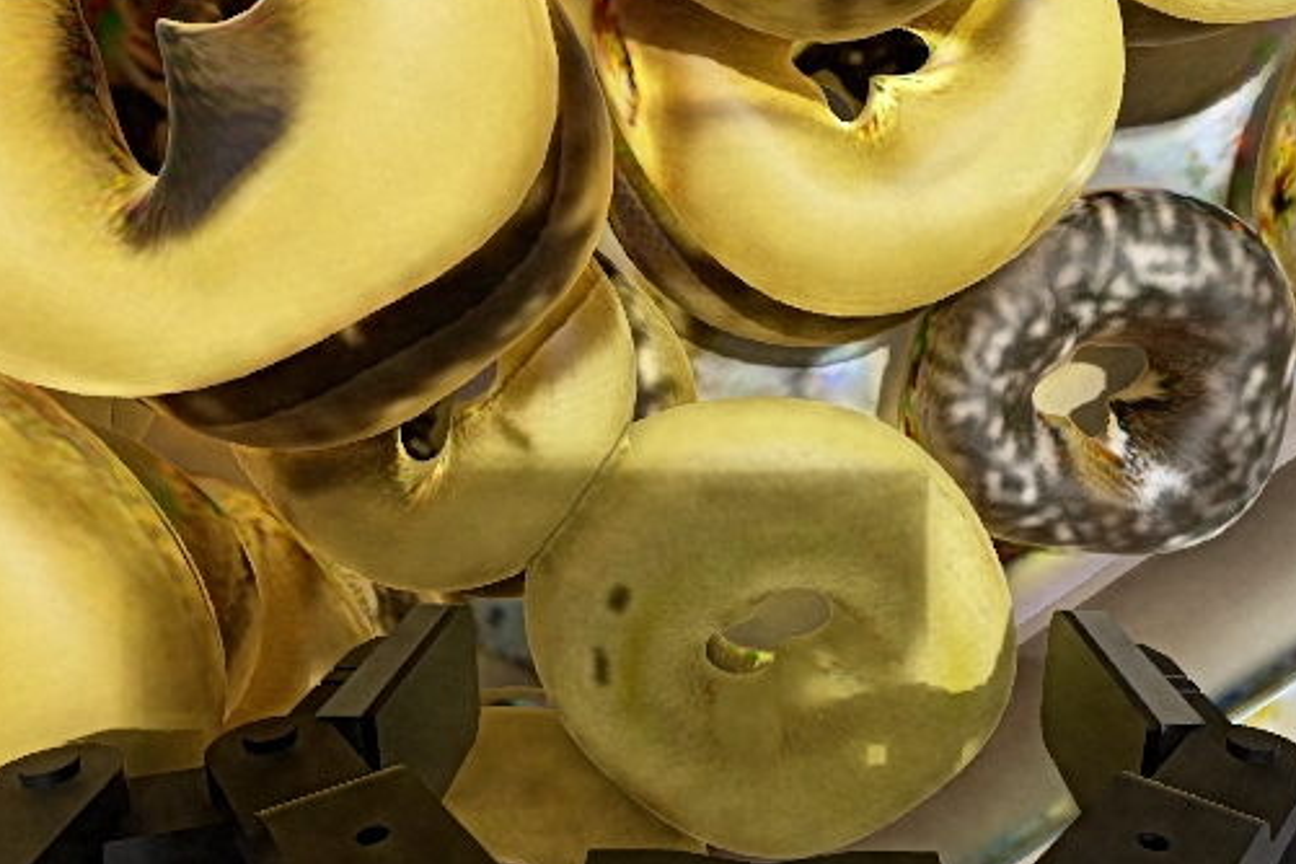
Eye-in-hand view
The real-world width of the yellow donut near <896, 518> is close to eight centimetres.
